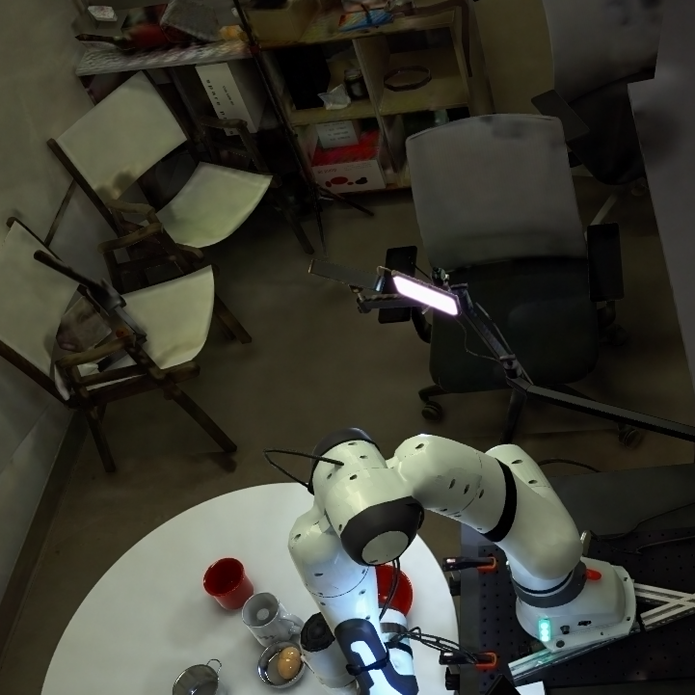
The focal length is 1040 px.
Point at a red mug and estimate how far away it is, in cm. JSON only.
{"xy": [222, 580], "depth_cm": 229.4}
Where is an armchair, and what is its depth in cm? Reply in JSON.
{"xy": [18, 286], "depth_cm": 326.4}
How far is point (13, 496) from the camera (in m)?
3.286
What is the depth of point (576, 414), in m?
3.345
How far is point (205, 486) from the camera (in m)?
3.444
